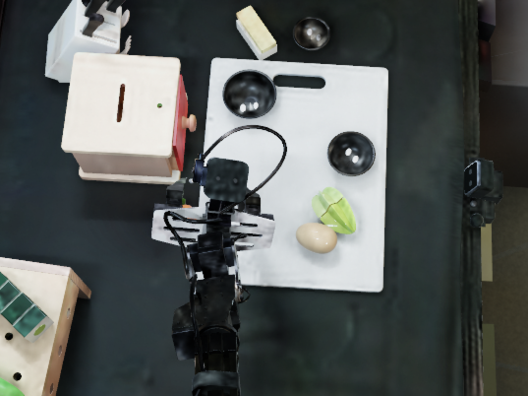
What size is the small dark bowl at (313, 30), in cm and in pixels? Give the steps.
True size ~ 5.8 cm
Opposite edges: (293, 33), (330, 33)
Apparent size = 330 - 293 = 37 px
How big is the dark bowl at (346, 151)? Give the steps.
True size ~ 7.0 cm
Opposite edges: (327, 153), (375, 153)
Apparent size = 375 - 327 = 48 px
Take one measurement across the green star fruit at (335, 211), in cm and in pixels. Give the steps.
True size ~ 7.6 cm
Opposite edges: (317, 193), (354, 230)
Apparent size = sqrt((354 - 317)**2 + (230 - 193)**2) = 52 px
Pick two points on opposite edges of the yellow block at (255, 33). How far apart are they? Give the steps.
True size ~ 8.1 cm
Opposite edges: (239, 10), (270, 55)
Apparent size = sqrt((270 - 239)**2 + (55 - 10)**2) = 55 px
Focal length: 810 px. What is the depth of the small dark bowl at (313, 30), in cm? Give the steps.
Distance from the camera = focal length * true size / apparent size = 810 * 5.8 / 37 = 127.0 cm
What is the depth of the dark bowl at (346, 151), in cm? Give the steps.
Distance from the camera = focal length * true size / apparent size = 810 * 7.0 / 48 = 118.1 cm
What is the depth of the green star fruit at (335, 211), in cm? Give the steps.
Distance from the camera = focal length * true size / apparent size = 810 * 7.6 / 52 = 118.4 cm
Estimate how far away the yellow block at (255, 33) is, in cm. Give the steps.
Distance from the camera = focal length * true size / apparent size = 810 * 8.1 / 55 = 119.3 cm
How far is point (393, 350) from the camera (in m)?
1.145
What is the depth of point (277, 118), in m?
1.225
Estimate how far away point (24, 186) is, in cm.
119.5
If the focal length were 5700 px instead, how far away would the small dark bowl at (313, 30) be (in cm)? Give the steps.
Distance from the camera = focal length * true size / apparent size = 5700 * 5.8 / 37 = 893.5 cm
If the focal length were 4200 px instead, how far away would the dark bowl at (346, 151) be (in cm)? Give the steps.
Distance from the camera = focal length * true size / apparent size = 4200 * 7.0 / 48 = 612.5 cm
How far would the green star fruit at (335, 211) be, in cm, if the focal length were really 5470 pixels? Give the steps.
Distance from the camera = focal length * true size / apparent size = 5470 * 7.6 / 52 = 799.5 cm
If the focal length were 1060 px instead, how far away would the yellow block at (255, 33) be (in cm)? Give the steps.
Distance from the camera = focal length * true size / apparent size = 1060 * 8.1 / 55 = 156.1 cm
